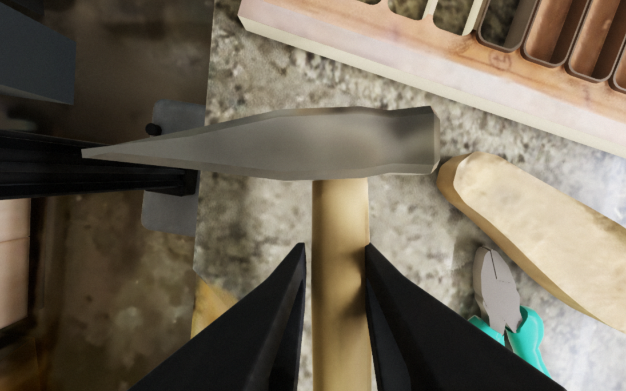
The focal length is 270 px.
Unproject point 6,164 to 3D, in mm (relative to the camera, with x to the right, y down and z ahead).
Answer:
(-428, -44, 402)

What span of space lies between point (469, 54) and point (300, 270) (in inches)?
5.30

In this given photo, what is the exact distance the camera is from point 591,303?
128 mm

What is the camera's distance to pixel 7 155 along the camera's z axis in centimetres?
41.4

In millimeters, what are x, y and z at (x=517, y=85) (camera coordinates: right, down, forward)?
(106, -57, 130)

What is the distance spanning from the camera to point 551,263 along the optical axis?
0.128 meters

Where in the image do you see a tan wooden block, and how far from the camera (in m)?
[537,213], 0.126 m

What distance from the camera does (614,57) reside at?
0.409 feet

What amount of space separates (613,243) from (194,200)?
1001 mm

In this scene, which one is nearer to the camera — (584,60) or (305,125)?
(305,125)

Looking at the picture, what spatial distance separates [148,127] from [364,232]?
101.6cm

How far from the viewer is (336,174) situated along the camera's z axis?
3.68 inches

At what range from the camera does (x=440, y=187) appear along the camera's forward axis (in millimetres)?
146

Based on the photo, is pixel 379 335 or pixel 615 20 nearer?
pixel 379 335

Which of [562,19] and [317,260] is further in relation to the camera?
[562,19]

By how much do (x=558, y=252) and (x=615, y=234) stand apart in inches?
1.17

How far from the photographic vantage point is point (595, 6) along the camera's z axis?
0.433 ft

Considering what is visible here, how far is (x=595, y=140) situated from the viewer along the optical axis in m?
0.133

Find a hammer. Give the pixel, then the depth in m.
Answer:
[314,140], 0.091 m
